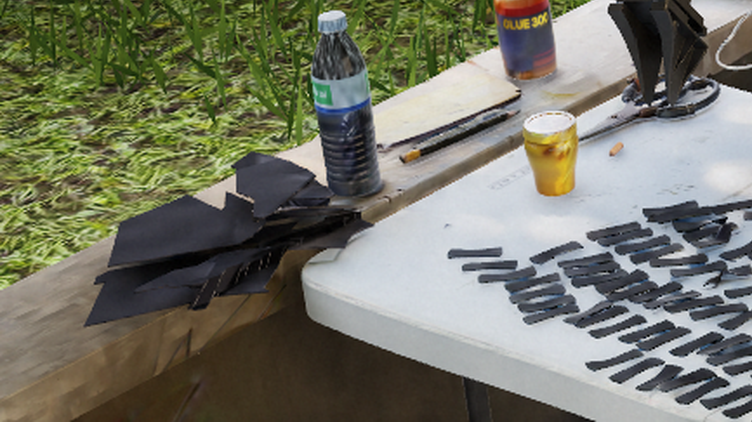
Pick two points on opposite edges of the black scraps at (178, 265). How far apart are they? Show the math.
Physical span ≈ 30.2 cm
Edge pixels: (90, 313), (326, 185)
Apparent span = √((326 - 90)² + (313 - 185)²) = 268 px
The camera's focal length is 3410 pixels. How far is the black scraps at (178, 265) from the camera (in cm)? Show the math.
Distance = focal length × physical span / apparent span = 3410 × 30.2 / 268 = 384.3 cm
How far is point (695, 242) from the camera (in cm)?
357.3
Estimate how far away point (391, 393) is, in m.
3.865
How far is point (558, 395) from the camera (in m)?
3.360
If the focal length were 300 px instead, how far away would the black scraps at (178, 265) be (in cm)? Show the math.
Distance = focal length × physical span / apparent span = 300 × 30.2 / 268 = 33.8 cm
